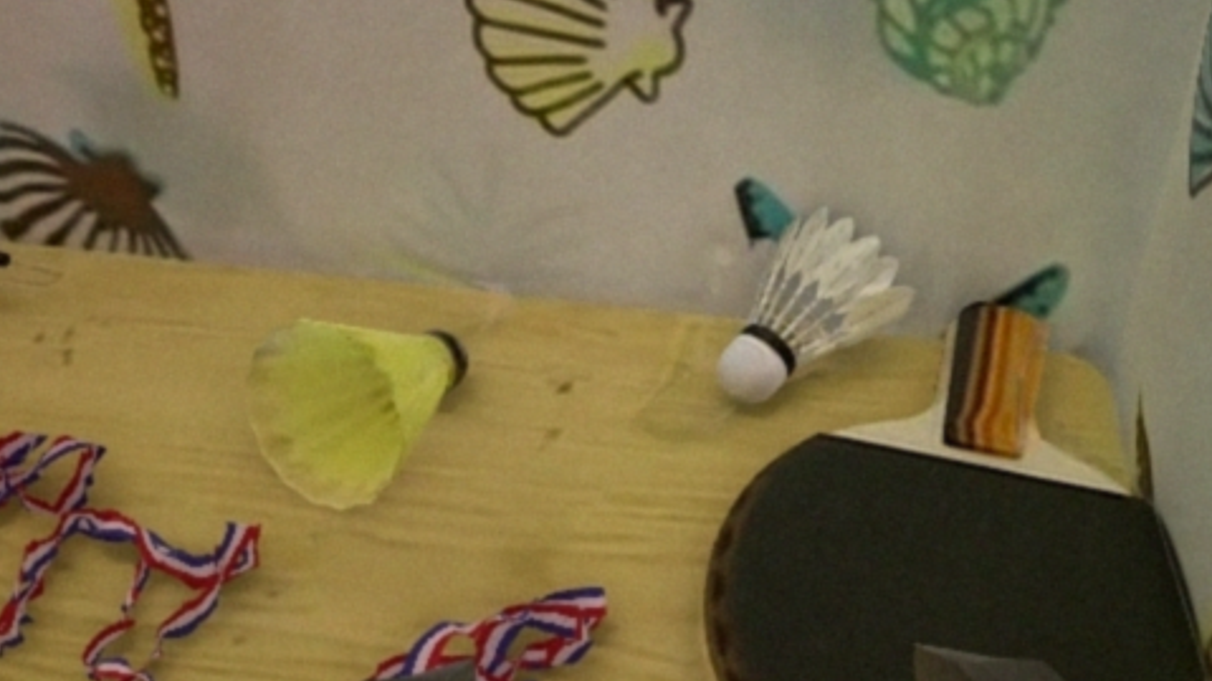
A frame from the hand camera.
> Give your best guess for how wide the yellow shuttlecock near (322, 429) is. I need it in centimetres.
Around 6.8 centimetres, I'd say.
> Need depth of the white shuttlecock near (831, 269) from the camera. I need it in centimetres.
Around 52.6 centimetres.
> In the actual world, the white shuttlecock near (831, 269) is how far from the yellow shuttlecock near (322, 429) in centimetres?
Looks like 20.9 centimetres.
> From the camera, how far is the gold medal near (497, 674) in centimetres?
About 41.5 centimetres.
